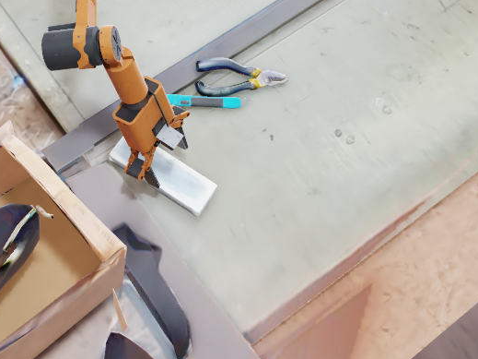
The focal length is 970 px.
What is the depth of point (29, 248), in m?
1.441
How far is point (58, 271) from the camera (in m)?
1.575
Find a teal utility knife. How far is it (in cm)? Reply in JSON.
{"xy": [194, 102], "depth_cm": 168.2}
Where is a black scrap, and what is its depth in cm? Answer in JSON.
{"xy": [135, 258], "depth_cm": 159.1}
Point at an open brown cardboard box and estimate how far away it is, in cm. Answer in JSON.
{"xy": [16, 297], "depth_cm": 155.1}
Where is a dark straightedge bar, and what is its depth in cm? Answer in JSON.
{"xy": [279, 8], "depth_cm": 177.0}
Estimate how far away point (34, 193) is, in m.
1.615
